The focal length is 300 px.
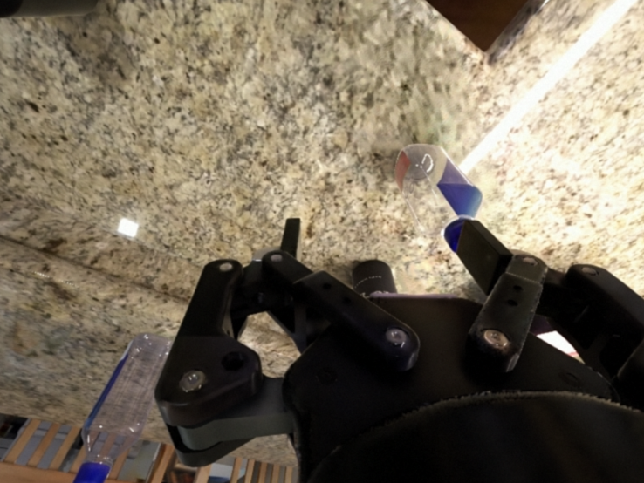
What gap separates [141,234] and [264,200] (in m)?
0.21

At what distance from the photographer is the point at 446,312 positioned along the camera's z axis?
0.10 meters

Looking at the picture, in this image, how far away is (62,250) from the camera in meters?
0.42

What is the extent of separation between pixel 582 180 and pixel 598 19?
20.2 centimetres

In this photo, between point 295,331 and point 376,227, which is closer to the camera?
point 295,331

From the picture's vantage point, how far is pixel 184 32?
32.0 centimetres

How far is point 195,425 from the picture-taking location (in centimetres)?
7.0

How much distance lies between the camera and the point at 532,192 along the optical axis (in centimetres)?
44.2

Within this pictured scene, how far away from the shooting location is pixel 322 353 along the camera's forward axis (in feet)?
0.27

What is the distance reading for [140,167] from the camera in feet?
1.36

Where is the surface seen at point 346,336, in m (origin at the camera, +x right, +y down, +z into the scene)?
(0.007, 0.026, 0.084)

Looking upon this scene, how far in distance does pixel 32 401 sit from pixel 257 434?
797 millimetres

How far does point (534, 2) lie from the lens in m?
0.32

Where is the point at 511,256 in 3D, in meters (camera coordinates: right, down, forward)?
(0.079, 0.006, 0.126)

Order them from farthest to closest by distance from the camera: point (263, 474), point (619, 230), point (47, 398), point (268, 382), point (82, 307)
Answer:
point (263, 474), point (47, 398), point (619, 230), point (82, 307), point (268, 382)

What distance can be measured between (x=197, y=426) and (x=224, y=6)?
1.235 ft

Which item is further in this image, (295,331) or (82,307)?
(82,307)
